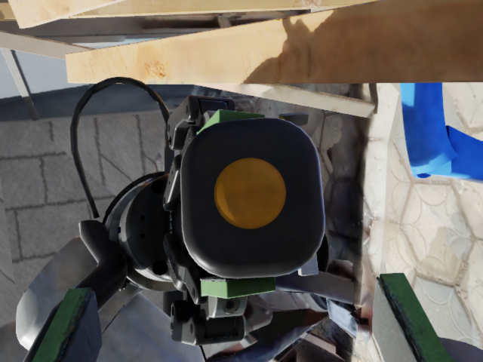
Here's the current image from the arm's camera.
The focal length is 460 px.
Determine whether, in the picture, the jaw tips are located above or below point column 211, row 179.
Below
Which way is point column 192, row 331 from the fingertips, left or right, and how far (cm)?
2.1cm left
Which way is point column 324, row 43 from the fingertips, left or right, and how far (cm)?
6.8cm right
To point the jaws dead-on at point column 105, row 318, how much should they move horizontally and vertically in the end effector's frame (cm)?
10.7cm left and 16.5cm down
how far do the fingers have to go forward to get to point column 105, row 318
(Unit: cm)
~17.6cm
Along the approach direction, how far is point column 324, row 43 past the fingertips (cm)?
~21.3cm
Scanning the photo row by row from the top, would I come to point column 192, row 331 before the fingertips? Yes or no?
No
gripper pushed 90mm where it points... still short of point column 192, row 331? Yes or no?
No
